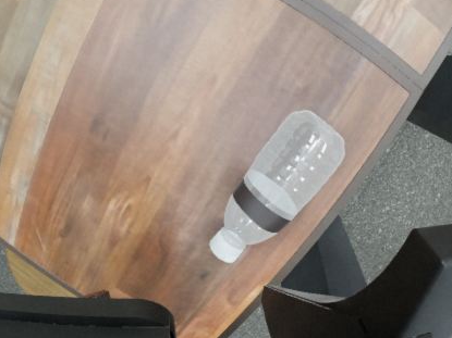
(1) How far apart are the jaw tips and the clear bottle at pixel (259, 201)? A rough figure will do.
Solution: ~0.15m
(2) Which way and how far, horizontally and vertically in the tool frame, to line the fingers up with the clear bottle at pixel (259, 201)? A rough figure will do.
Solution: right: 0.07m / down: 0.04m
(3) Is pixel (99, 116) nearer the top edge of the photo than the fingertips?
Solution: yes
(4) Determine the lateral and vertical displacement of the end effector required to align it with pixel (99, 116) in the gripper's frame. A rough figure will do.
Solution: left: 0.09m / up: 0.01m
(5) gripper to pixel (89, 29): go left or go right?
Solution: left
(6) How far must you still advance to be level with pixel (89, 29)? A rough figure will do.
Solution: ~0.25m
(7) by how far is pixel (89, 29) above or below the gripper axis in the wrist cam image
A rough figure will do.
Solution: up: 0.10m
